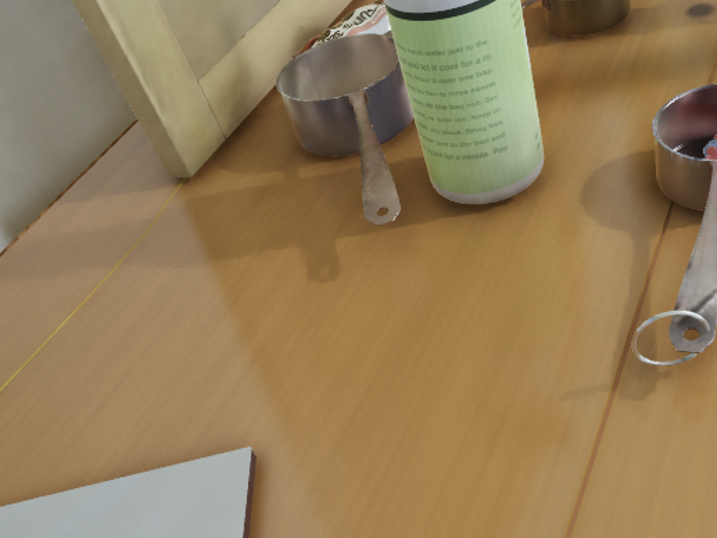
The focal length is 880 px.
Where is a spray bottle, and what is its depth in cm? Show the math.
Location: (474, 61)
Edge pixels: (409, 100), (532, 81)
Size in pixels = sqrt((532 - 409)**2 + (100 - 81)**2) = 124 px
Real size ~ 6.4 cm
Depth = focal length * real size / size in pixels = 880 * 6.4 / 124 = 45.4 cm
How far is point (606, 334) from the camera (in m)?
0.40
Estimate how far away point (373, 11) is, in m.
0.65
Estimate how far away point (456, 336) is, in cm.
41.8
